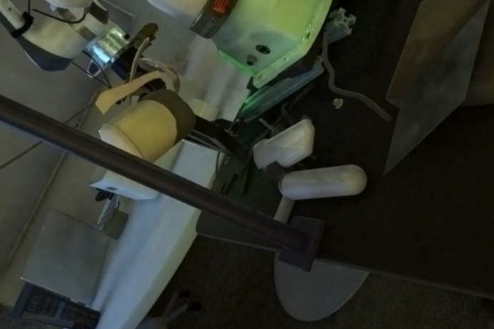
Operator: From this vantage point, how far off is the cream-yellow cylinder at (146, 125)?
[a] 106.2 cm
[b] 67.5 cm
Robot: b
Operator: Of the white rounded blocks at (295, 176) and the dark container at (38, 298), which one is farther from the camera?
[a] the white rounded blocks
[b] the dark container
Robot: b
Operator: Depth reading at the loose sheet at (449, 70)?
[a] 19.3 cm
[b] 90.9 cm
[c] 197.0 cm
[d] 41.9 cm
Robot: d
